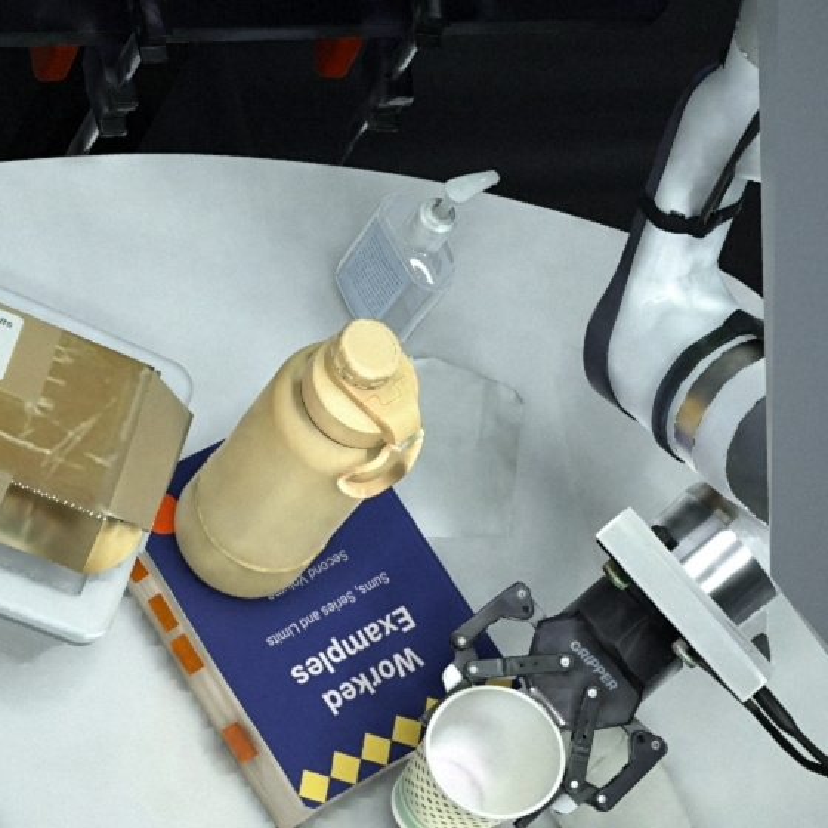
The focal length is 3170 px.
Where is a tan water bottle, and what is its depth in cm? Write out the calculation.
Location: (228, 531)
Edges: (229, 433), (342, 523)
Size in pixels = √((342 − 229)² + (523 − 433)²) = 144 px
Real size ≈ 8.9 cm
Distance from the camera = focal length × real size / size in pixels = 3170 × 8.9 / 144 = 195.9 cm
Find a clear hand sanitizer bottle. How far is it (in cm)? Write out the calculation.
Location: (398, 234)
Edges: (374, 210), (456, 267)
Size in pixels = √((456 − 374)² + (267 − 210)²) = 100 px
Real size ≈ 6.9 cm
Distance from the camera = focal length × real size / size in pixels = 3170 × 6.9 / 100 = 218.7 cm
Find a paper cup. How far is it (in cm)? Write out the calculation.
Location: (481, 769)
Edges: (412, 756), (564, 756)
Size in pixels = 564 − 412 = 152 px
Real size ≈ 9.4 cm
Distance from the camera = focal length × real size / size in pixels = 3170 × 9.4 / 152 = 196.0 cm
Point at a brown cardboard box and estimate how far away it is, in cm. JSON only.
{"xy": [6, 416], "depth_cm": 189.3}
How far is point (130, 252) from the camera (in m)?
2.18
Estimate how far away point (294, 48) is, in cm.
319.9
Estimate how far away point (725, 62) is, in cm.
180.0
